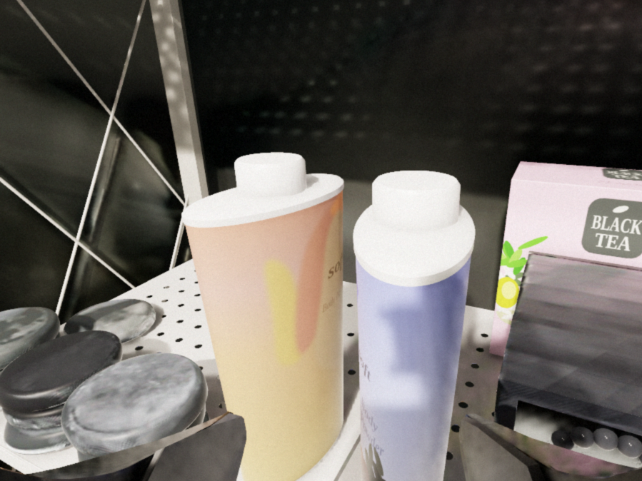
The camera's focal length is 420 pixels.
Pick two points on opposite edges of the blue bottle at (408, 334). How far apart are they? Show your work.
Real size ≈ 4.4 cm
Edges: (358, 334), (461, 334)
Apparent size = 461 - 358 = 103 px
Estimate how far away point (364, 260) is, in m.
0.153
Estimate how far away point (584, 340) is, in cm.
23.3
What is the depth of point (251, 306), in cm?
21.7
